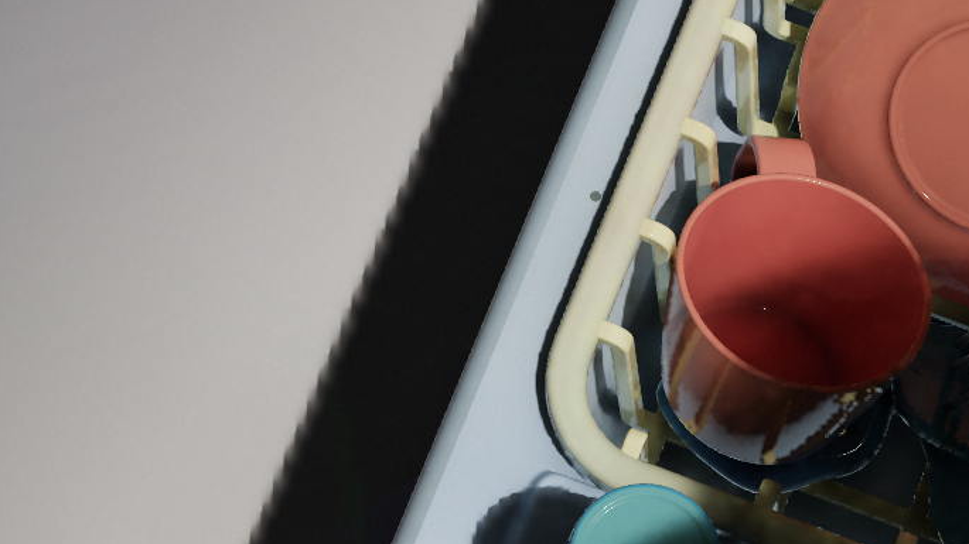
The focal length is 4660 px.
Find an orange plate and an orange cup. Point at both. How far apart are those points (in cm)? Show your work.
Orange plate: at (944, 43), depth ≈ 103.7 cm
Orange cup: at (798, 304), depth ≈ 106.0 cm
Difference in the image plane ≈ 6.6 cm
Depth difference = 106.0 - 103.7 = 2.3 cm
Distance = sqrt(difference in the image plane^2 + depth difference^2) = sqrt(6.6^2 + 2.3^2) = 7.0 cm
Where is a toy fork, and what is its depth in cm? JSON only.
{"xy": [964, 496], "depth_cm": 105.0}
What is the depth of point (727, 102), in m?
1.084
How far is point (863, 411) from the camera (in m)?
1.027
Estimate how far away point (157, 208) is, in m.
1.119
